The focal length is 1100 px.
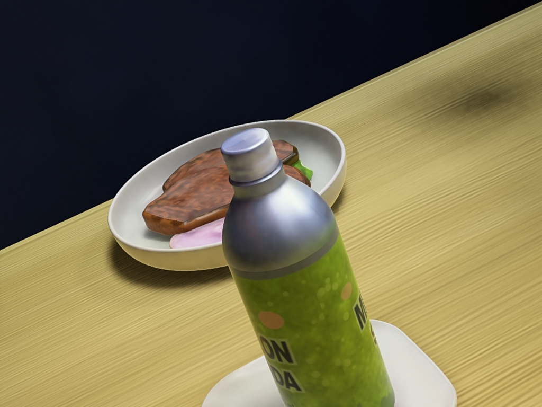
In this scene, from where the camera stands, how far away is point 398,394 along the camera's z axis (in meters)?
0.655

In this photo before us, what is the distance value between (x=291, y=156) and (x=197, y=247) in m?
0.163

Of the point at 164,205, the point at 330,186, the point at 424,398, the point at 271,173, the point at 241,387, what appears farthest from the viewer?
the point at 164,205

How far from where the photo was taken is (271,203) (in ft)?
1.871

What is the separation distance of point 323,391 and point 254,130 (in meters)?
0.150

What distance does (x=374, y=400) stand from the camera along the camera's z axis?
62.3cm

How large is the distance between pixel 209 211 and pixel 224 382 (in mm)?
227

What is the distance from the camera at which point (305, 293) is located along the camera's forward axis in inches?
22.82

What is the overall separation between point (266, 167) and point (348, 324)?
3.93 inches

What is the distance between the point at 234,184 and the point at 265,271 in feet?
0.157

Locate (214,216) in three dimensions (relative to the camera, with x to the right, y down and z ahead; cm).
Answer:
(-4.6, 1.1, 89.8)

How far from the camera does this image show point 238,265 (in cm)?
58.1

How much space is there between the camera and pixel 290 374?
0.609 m

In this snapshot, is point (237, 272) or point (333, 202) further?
point (333, 202)

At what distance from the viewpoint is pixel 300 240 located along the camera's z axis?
0.569 meters

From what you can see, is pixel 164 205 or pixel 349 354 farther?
pixel 164 205

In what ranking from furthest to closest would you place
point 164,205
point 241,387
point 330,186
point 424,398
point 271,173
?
point 164,205, point 330,186, point 241,387, point 424,398, point 271,173

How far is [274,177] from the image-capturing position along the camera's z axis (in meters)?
0.570

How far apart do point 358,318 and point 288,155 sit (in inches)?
14.13

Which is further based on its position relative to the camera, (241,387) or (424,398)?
(241,387)

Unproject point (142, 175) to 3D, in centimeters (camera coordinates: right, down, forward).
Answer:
(-11.3, -2.5, 97.0)

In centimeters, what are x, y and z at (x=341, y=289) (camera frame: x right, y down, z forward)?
(3.8, 4.6, 59.2)

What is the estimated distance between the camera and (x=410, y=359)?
0.672 metres
